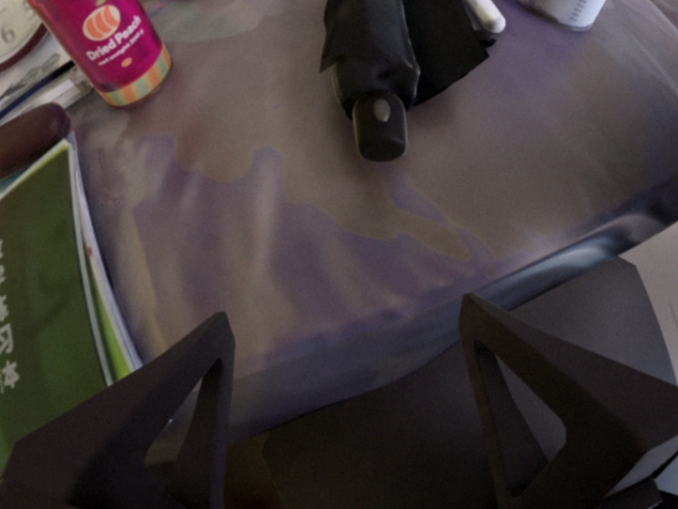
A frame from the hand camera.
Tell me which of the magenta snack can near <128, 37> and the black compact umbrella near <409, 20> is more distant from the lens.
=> black compact umbrella
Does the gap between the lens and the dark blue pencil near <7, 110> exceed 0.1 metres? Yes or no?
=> yes
